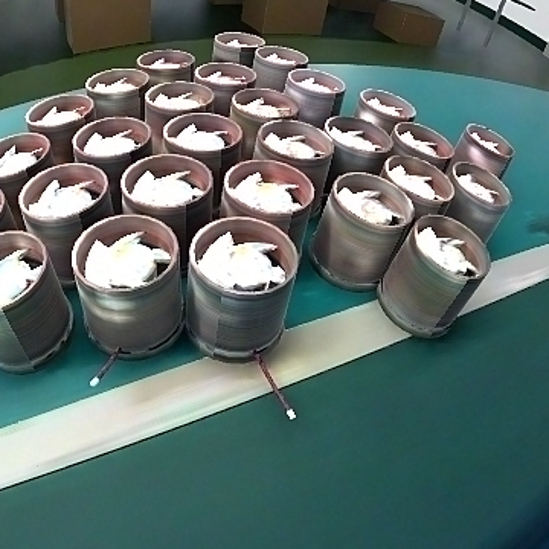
Is point <473, 331> nearer than 10 cm to the camera or not? (yes/no)
no
How far away does the grey-brown cylinder @ <130, 304> sit from the point where this was shot?
20.8 cm
Work out how far point <199, 380> is from the camera's viewpoint.
24.1 cm
